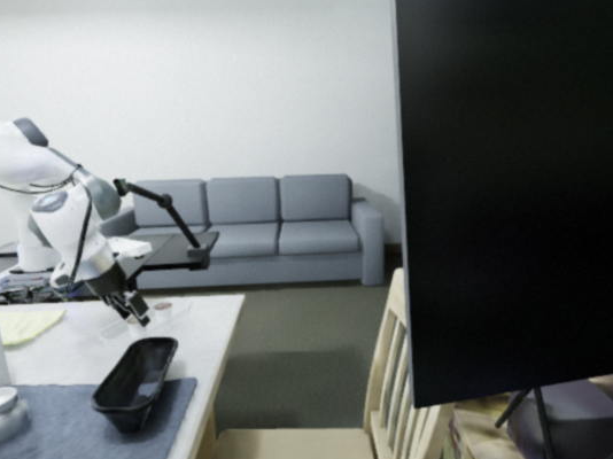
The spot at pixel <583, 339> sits 20.9 inches from the camera.
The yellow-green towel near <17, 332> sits 40.7 inches from the camera.
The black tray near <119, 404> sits 28.1 inches from the camera.
